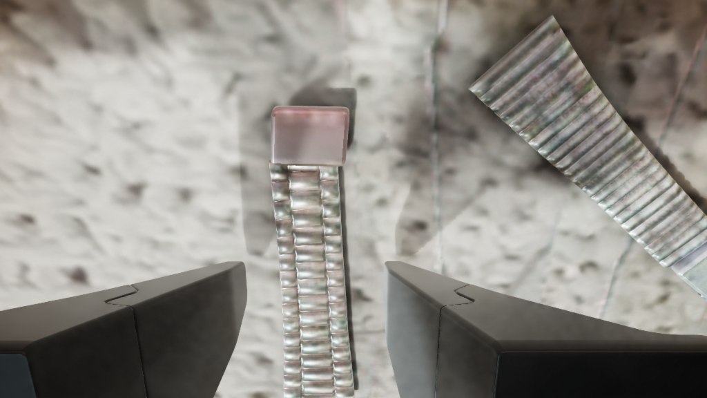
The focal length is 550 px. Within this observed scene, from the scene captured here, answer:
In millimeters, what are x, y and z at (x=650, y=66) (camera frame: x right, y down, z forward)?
(62, -27, 113)

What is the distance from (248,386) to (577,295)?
9.4cm

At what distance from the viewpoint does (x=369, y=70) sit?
0.114 metres

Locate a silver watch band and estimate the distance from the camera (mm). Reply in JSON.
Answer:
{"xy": [544, 61], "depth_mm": 110}

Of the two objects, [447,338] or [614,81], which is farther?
[614,81]

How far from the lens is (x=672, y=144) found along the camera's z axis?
121 millimetres

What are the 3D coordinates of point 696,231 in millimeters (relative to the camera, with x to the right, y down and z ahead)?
(80, 8, 128)

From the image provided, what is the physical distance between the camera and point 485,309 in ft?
0.239

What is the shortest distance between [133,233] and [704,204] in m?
0.136

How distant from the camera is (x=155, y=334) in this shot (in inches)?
3.22

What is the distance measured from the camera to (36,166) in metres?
0.124

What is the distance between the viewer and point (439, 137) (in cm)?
12.1

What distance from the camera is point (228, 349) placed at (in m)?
0.114

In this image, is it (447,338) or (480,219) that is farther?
(480,219)

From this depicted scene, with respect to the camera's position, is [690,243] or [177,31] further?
[690,243]

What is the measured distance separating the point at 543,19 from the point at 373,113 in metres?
0.039

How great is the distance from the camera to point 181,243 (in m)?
0.134

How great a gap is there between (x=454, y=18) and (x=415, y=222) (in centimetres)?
4.8
